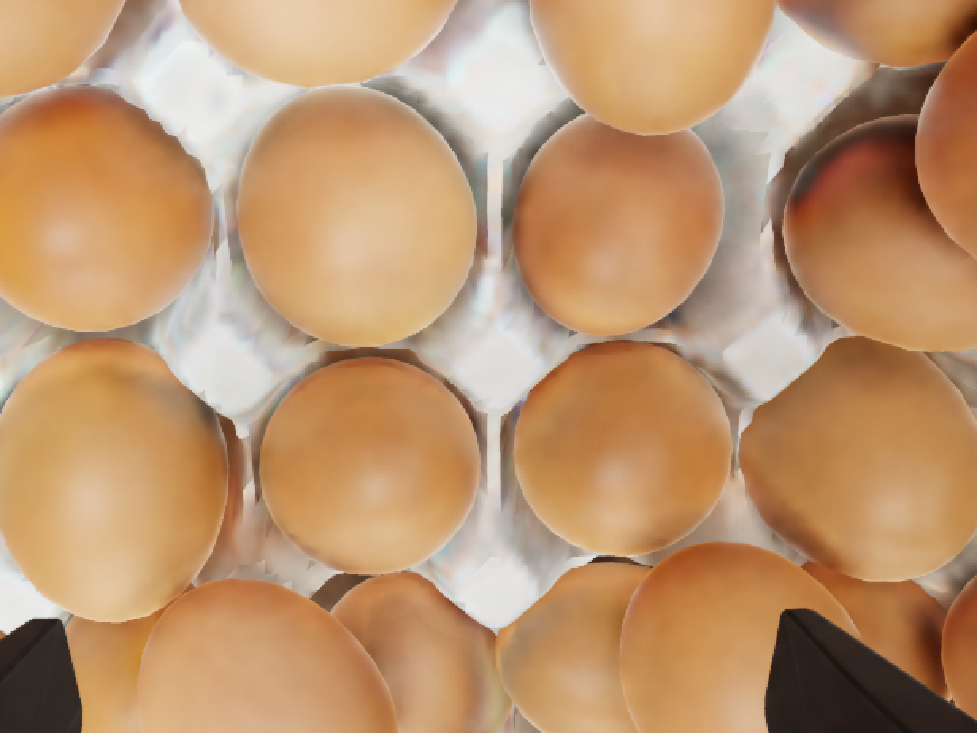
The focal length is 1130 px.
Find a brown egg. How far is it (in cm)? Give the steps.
Pixel: (373, 197)
Endpoints: (249, 268), (459, 163)
Span in pixels = sqrt((459 - 249)^2 + (268 - 163)^2) = 235 px
Physical span: about 4.1 cm
Distance from the camera = focal length * physical span / span in pixels = 1130 * 4.1 / 235 = 19.7 cm
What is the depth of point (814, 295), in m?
0.196
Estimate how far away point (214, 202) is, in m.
0.204
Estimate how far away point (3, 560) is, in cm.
22.3
